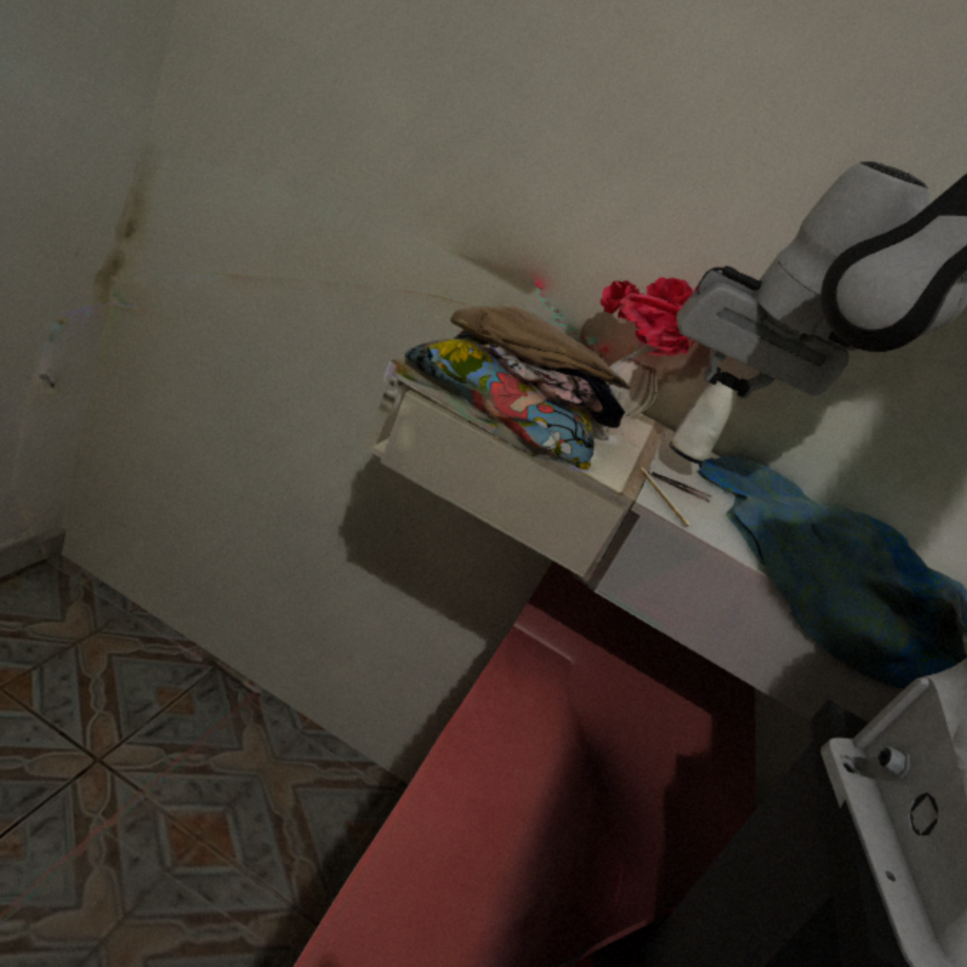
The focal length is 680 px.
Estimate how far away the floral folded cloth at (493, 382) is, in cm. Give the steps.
True size ≈ 22.4 cm
Edges: (432, 341), (593, 450)
Size in the image = √((593 - 432)² + (450 - 341)²) = 194 px
Distance = focal length × true size / size in the image = 680 × 22.4 / 194 = 78.5 cm
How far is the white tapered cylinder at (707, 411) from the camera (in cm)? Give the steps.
True size ≈ 11.9 cm
Edges: (683, 458), (728, 373)
Size in the image = √((728 - 683)² + (458 - 373)²) = 96 px
Distance = focal length × true size / size in the image = 680 × 11.9 / 96 = 84.3 cm
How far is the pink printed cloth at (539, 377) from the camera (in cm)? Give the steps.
True size ≈ 12.7 cm
Edges: (497, 361), (599, 400)
Size in the image = √((599 - 497)² + (400 - 361)²) = 109 px
Distance = focal length × true size / size in the image = 680 × 12.7 / 109 = 79.2 cm
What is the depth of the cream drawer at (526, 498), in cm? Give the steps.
True size ≈ 27.8 cm
Edges: (394, 424), (605, 542)
Size in the image = √((605 - 394)² + (542 - 424)²) = 242 px
Distance = focal length × true size / size in the image = 680 × 27.8 / 242 = 78.1 cm
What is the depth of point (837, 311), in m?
0.619
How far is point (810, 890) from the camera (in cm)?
44.2
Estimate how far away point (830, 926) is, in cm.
42.4
